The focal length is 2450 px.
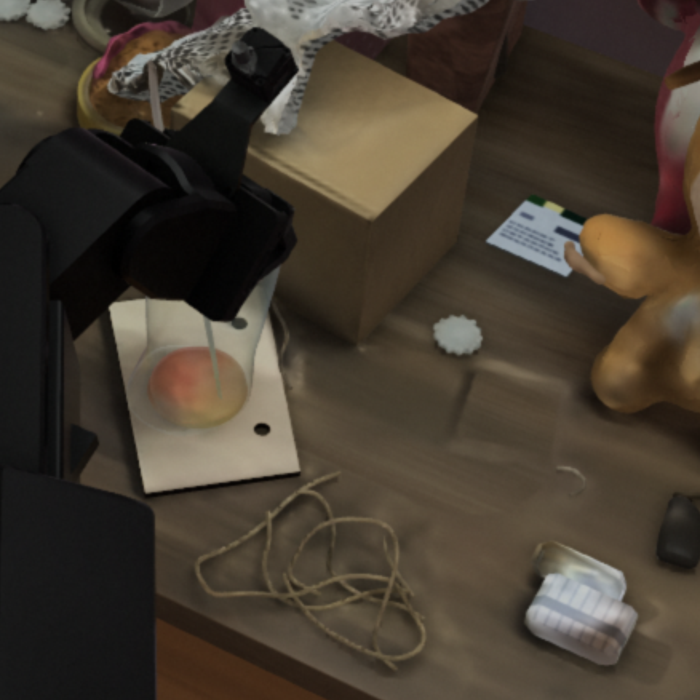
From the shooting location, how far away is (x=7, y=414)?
42.21 inches

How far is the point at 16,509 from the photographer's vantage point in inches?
40.03

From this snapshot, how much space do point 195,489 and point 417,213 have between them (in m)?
0.221

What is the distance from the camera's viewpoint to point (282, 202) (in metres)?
1.256

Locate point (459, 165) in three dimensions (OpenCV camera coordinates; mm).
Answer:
(68, -115, 1534)

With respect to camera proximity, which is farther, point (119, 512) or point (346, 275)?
point (346, 275)

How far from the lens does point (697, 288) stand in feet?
4.814

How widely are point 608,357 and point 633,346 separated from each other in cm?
2.0

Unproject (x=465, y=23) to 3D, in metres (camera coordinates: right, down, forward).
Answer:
(0.074, -0.210, 1.582)

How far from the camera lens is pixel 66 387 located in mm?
1101

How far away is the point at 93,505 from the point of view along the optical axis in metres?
1.042

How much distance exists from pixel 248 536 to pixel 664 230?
31.5 cm

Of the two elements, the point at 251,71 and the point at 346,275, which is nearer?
the point at 251,71

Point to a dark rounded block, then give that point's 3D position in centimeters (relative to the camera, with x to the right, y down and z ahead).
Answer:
[678, 528], at (19.3, 10.5, 145.6)

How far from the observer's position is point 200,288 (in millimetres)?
1242

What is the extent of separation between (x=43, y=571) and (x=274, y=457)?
46.8 cm

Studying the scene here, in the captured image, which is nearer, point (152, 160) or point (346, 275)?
point (152, 160)

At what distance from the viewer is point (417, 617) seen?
1402mm
